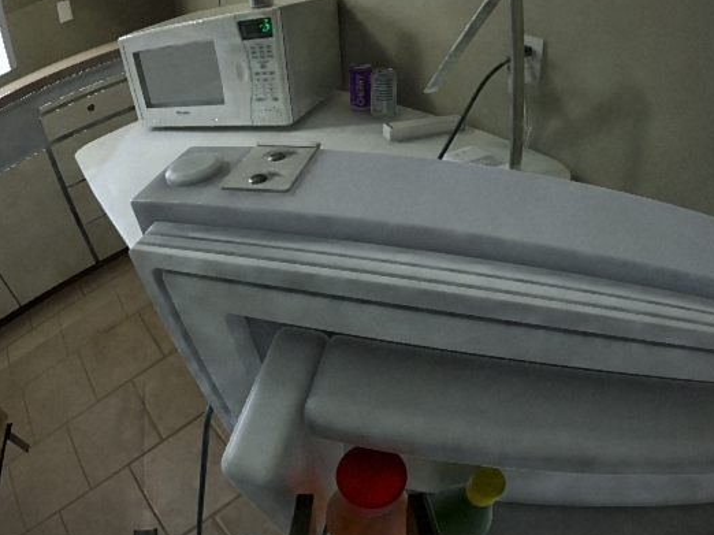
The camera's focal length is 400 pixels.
Input: If I want the fingers aimed exactly at point <364, 199>, how do I shift them without going forward? Use metres.
Output: right by 0.000 metres; up by 0.113 metres
Input: my fingertips and point <520, 523>: how far apart? Use metres.
Output: approximately 0.203 metres
Input: sideways move needed to align with point <342, 246>? Use metres.
Output: left by 0.007 metres
Input: how far forward along the tool axis is point <342, 246> relative to the finger tips
Use metres.
Output: approximately 0.006 metres
Input: how far do the fingers have to go forward to get to point <364, 199>
Use metres.
Output: approximately 0.012 metres
